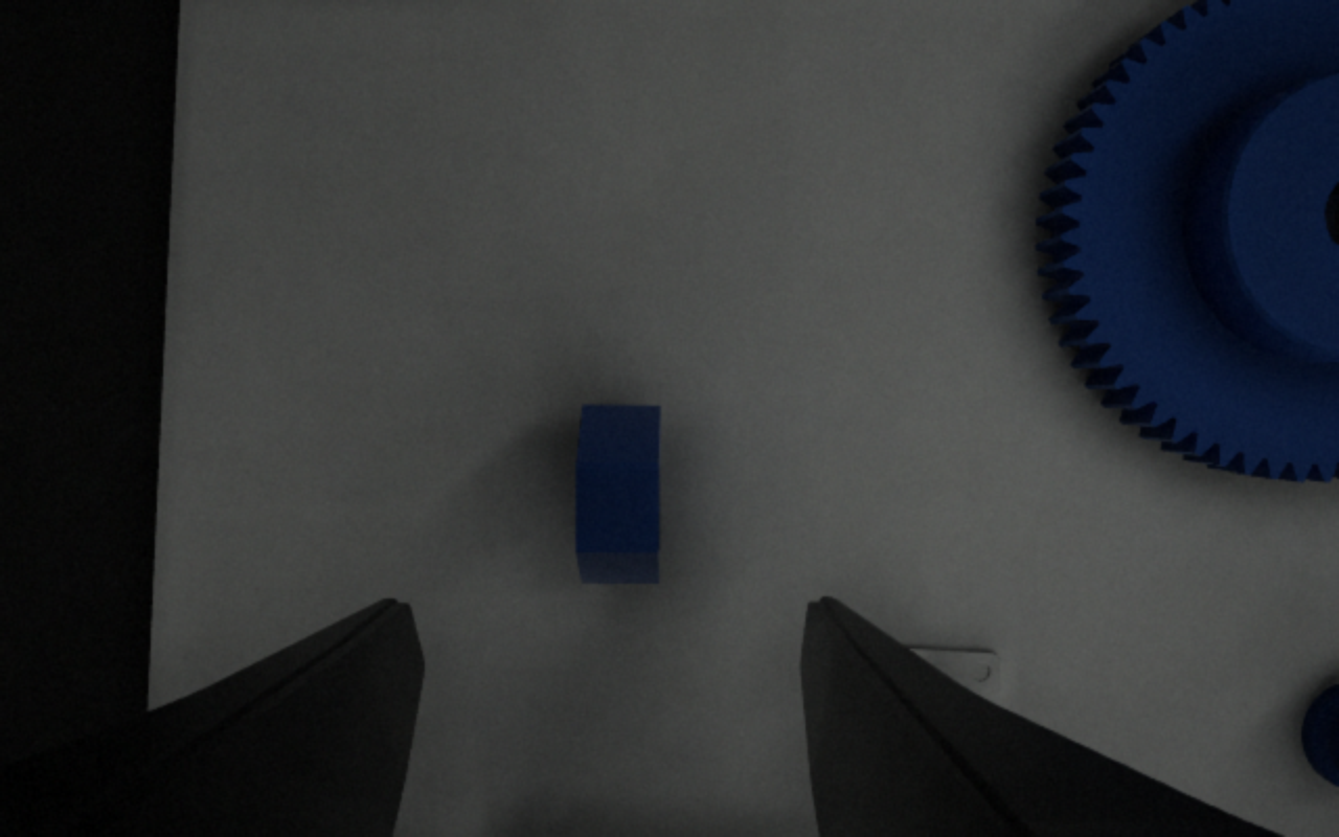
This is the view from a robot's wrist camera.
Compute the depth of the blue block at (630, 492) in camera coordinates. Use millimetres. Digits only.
125
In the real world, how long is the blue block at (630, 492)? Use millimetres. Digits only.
21
